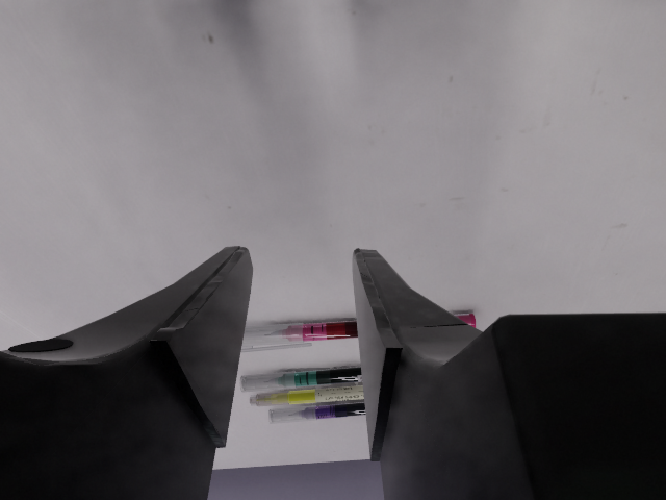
Q1. Relative to point [660, 384], how far back does the yellow pen located at [308, 394] sit in meters? Roughly is fine.
A1. 0.37 m.

Q2. Is the gap between the camera and point [423, 428] smaller than 0.03 m? True or false?
A2. False.

Q3. hey which is further back, the clear cap located at [263, 335] or point [124, 69]
A3. The clear cap located at [263, 335].

Q4. How much distance lies between point [256, 273] and the yellow pen located at [308, 394], point to point in meters? Roughly is fine.
A4. 0.16 m.

